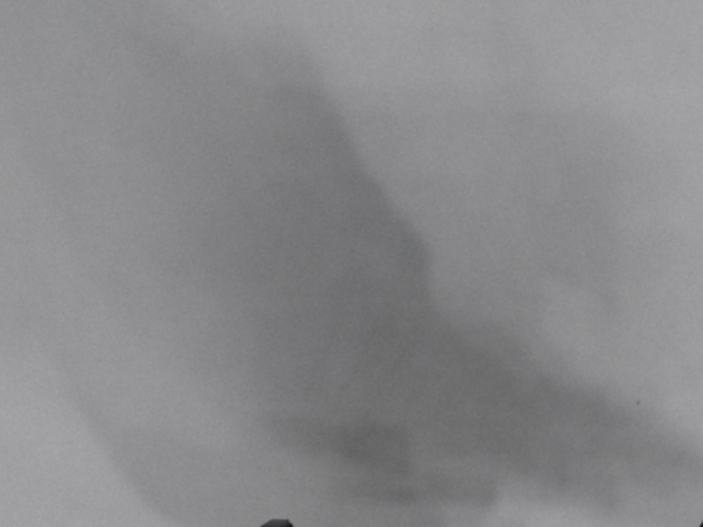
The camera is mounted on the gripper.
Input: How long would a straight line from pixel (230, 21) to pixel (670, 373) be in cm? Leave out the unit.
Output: 17.7
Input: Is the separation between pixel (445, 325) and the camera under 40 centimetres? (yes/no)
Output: Yes.
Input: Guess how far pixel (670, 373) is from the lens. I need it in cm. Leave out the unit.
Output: 17.5
